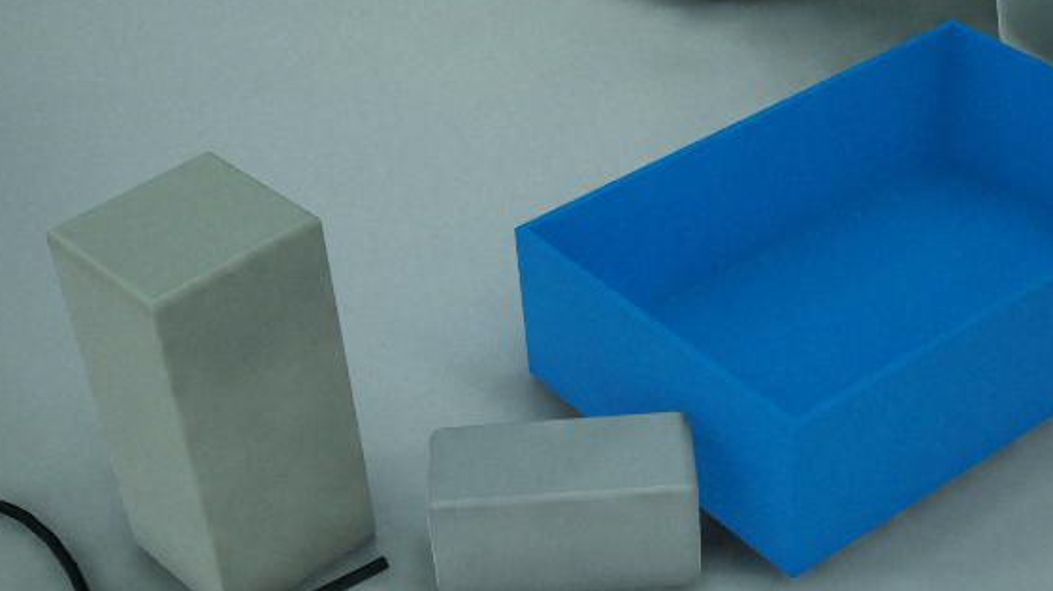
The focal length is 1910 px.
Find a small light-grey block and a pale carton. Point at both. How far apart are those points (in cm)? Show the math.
Small light-grey block: pixel (633, 479), depth ≈ 61.4 cm
Pale carton: pixel (215, 439), depth ≈ 59.1 cm
Offset across the image ≈ 13.1 cm
Depth offset = 61.4 − 59.1 = 2.3 cm
Total distance = √(offset across the image² + depth offset²) = √(13.1² + 2.3²) = 13.3 cm
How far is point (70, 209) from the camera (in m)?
0.84
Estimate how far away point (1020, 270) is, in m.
0.76
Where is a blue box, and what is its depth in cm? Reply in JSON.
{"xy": [861, 270], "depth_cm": 76.4}
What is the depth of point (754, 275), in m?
0.77
